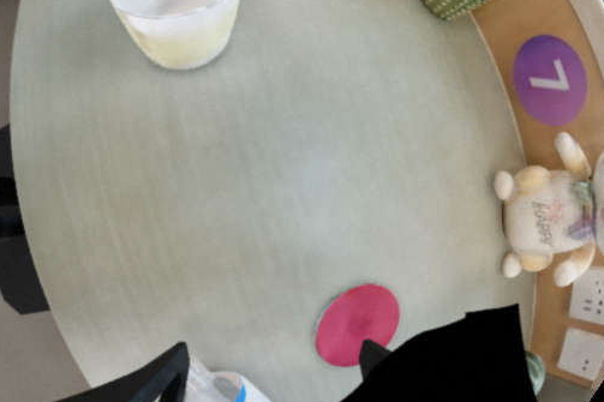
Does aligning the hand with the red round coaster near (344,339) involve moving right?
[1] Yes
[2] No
1
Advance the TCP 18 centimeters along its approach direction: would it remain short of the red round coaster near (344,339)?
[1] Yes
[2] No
2
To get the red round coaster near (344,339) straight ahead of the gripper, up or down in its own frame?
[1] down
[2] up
1
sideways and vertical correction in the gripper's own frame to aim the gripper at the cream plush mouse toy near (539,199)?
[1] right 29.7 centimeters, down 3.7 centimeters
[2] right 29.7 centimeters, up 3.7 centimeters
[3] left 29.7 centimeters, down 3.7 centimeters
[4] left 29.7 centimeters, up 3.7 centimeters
2
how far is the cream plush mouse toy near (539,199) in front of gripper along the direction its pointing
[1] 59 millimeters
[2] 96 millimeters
2
